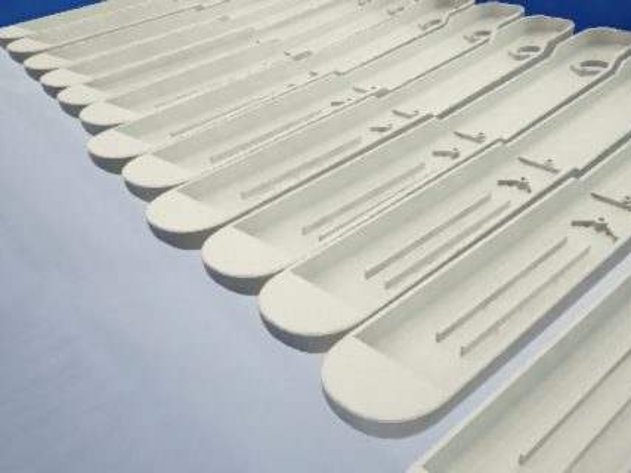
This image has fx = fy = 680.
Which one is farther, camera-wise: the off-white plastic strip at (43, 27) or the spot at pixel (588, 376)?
The off-white plastic strip at (43, 27).
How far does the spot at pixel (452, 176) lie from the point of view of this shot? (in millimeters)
215 mm.
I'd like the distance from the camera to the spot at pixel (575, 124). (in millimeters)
261 mm.
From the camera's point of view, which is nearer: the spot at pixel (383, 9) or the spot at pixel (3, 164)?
The spot at pixel (3, 164).
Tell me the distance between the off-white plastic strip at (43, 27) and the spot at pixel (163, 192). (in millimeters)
244 mm.
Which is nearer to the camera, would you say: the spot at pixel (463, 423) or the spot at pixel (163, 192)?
The spot at pixel (463, 423).
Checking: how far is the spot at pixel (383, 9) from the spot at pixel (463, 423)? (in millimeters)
329 mm.
